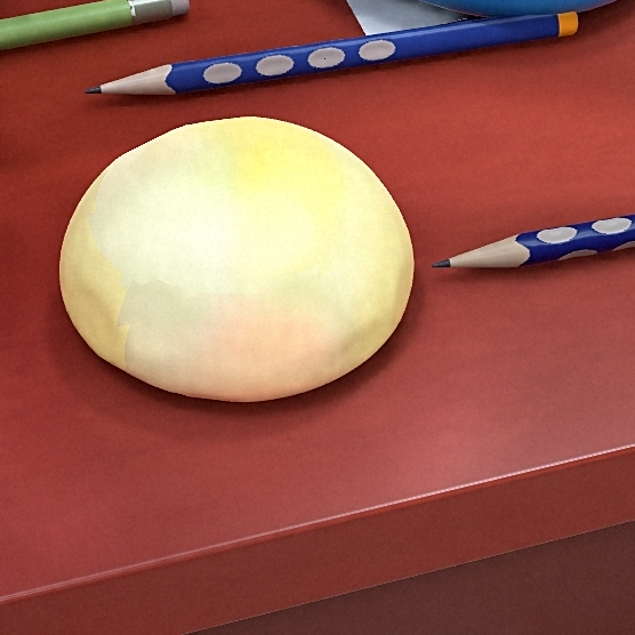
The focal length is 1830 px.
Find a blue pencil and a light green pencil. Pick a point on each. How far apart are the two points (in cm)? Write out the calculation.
Blue pencil: pixel (439, 37), depth: about 47.4 cm
Light green pencil: pixel (31, 23), depth: about 46.7 cm
Offset across the image: about 10.4 cm
Depth offset = 47.4 - 46.7 = 0.7 cm
Distance = sqrt(offset across the image^2 + depth offset^2) = sqrt(10.4^2 + 0.7^2) = 10.4 cm
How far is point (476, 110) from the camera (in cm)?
46.3
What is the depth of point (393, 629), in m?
0.397
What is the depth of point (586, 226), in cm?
42.0
